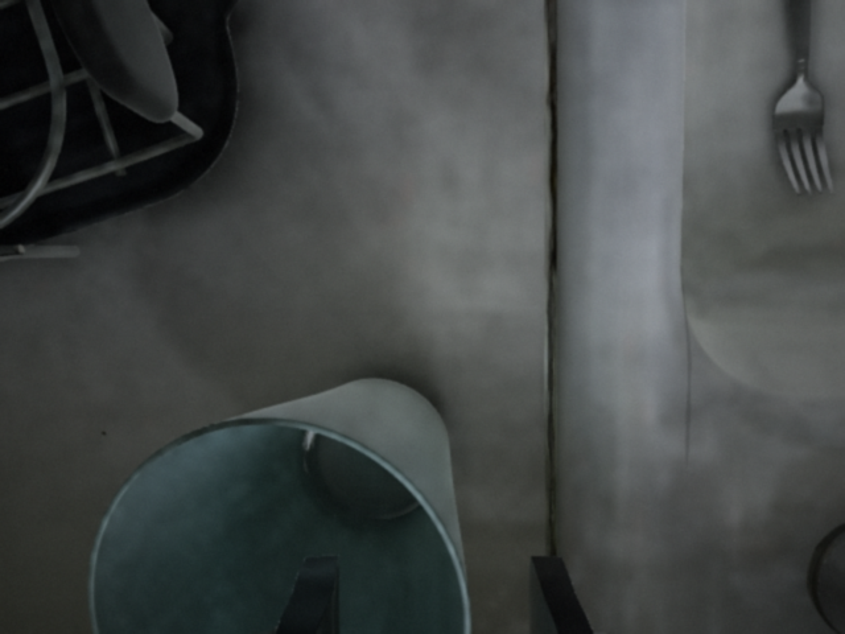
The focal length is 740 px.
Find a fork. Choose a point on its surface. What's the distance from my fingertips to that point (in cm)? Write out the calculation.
Where the fingertips would meet: at (434, 593), depth ~ 16.2 cm
Fork: at (794, 105), depth ~ 42.4 cm
Ahead = object depth - fingertip depth = 42.4 - 16.2 = 26.2 cm
Right of the fingertips ~ 21.1 cm
Down from the fingertips ~ -18.3 cm
Straight-line distance = sqrt(ahead**2 + right**2 + down**2) = sqrt(26.2**2 + 21.1**2 + (-18.3)**2) = 38.3 cm
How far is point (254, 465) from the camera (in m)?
0.244
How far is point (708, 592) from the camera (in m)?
0.273
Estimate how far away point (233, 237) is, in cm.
29.0
